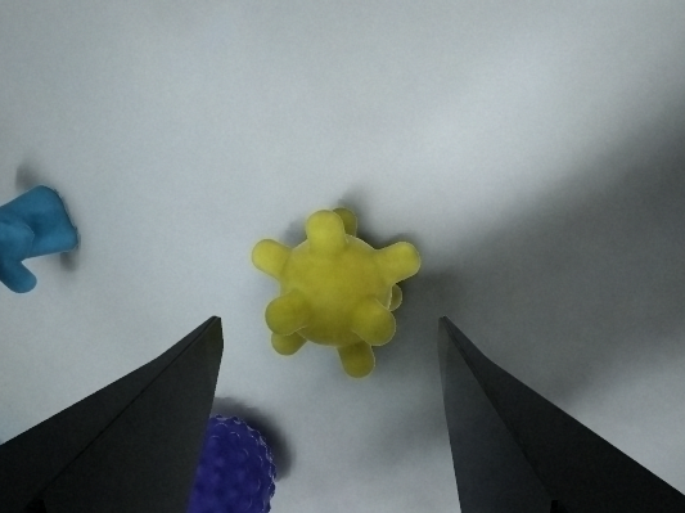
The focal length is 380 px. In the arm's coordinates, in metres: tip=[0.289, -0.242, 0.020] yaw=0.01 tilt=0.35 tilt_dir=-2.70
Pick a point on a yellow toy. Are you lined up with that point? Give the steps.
Yellow toy: at (360, 298)
Where the gripper would land: (349, 304)
Gap right in the picture ≈ 0.004 m
Gap up in the picture ≈ 0.002 m
Picture right, in the arm's axes = (cos(yaw), sin(yaw)) = (cos(0.01), sin(0.01)) = (1.000, 0.010)
Picture up, in the arm's axes = (-sin(yaw), cos(yaw)) = (-0.010, 1.000)
Move = gap right * picture right + gap up * picture up = 0.004 * (1.000, 0.010) + 0.002 * (-0.010, 1.000) = (0.004, 0.002) m
Target = tip + move = (0.289, -0.242) + (0.004, 0.002) = (0.293, -0.240) m
Distance to move = sqrt(0.004^2 + 0.002^2) = 0.004 m
Lined up (within 0.02 m)? 0.004 < 0.02, so yes
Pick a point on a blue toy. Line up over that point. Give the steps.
Blue toy: at (36, 208)
Where the gripper would land: (349, 304)
Gap right in the picture ≈ -0.219 m
Gap up in the picture ≈ 0.007 m
Picture right, in the arm's axes = (cos(yaw), sin(yaw)) = (cos(0.01), sin(0.01)) = (1.000, 0.010)
Picture up, in the arm's axes = (-sin(yaw), cos(yaw)) = (-0.010, 1.000)
Move = gap right * picture right + gap up * picture up = -0.219 * (1.000, 0.010) + 0.007 * (-0.010, 1.000) = (-0.219, 0.005) m
Target = tip + move = (0.289, -0.242) + (-0.219, 0.005) = (0.070, -0.237) m
Distance to move = sqrt((-0.219)^2 + 0.005^2) = 0.219 m
Already lined up (within 0.02 m)? 0.219 >= 0.02, so no
